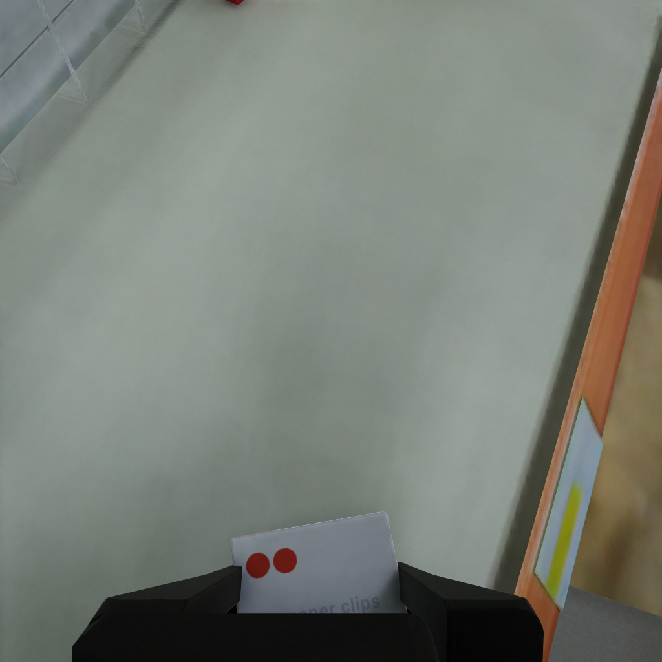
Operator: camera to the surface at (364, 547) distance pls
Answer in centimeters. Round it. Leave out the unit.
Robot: 19
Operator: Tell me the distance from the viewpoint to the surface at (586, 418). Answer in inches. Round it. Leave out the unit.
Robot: 11
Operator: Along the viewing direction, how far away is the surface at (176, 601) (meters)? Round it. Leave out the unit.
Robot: 0.13
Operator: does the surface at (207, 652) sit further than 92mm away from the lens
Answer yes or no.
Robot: yes
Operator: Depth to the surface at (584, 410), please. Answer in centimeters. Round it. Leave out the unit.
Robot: 27
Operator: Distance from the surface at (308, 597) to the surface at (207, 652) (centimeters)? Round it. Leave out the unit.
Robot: 7
